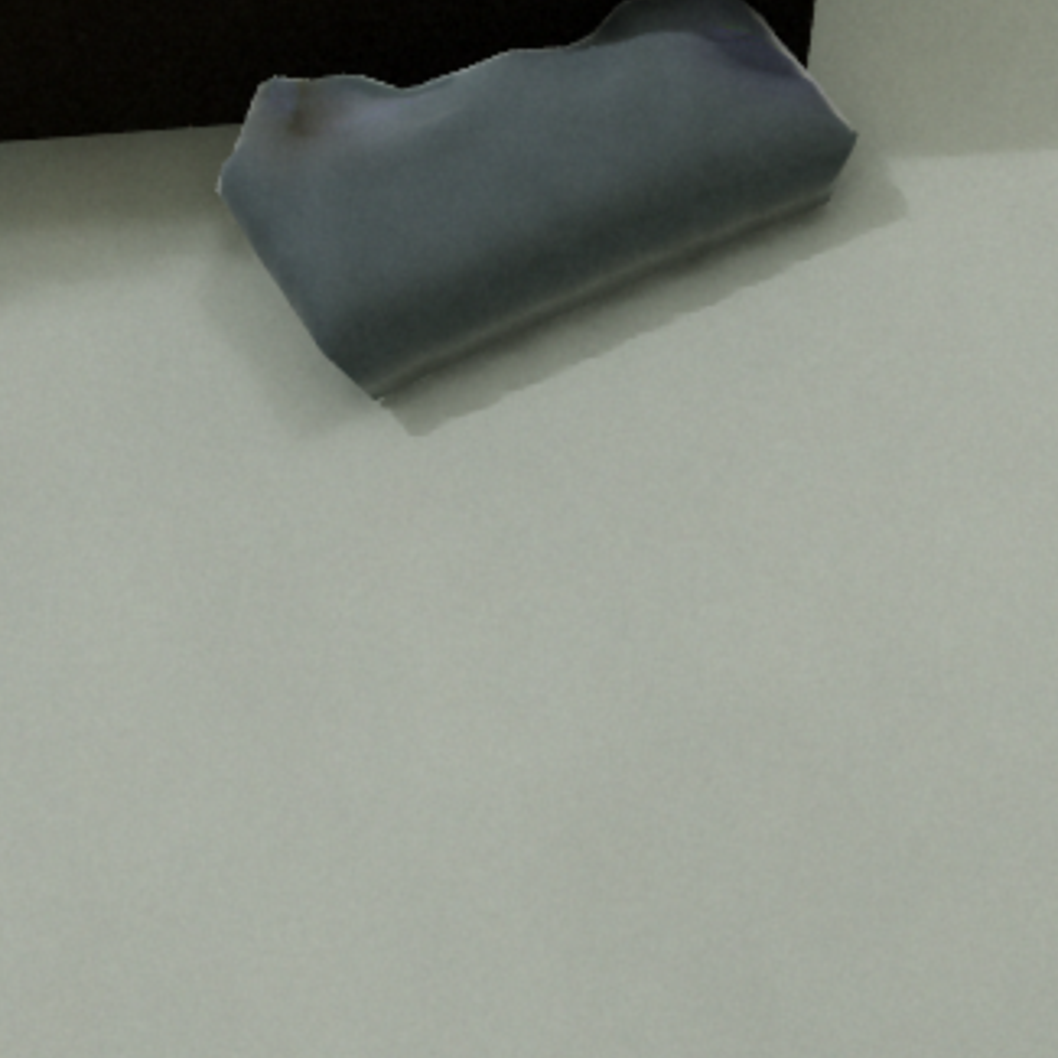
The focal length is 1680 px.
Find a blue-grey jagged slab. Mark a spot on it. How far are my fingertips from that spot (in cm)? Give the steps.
Where the fingertips would meet: pixel (689, 958), depth ~ 9.5 cm
Blue-grey jagged slab: pixel (587, 144), depth ~ 57.8 cm
Ahead = object depth - fingertip depth = 57.8 - 9.5 = 48.3 cm
Right of the fingertips ~ -1.9 cm
Down from the fingertips ~ -21.8 cm
Total distance = sqrt(ahead**2 + right**2 + down**2) = sqrt(48.3**2 + (-1.9)**2 + (-21.8)**2) = 53.0 cm
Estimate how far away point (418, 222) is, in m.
0.571
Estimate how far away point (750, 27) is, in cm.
60.1
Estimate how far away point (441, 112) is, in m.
0.580
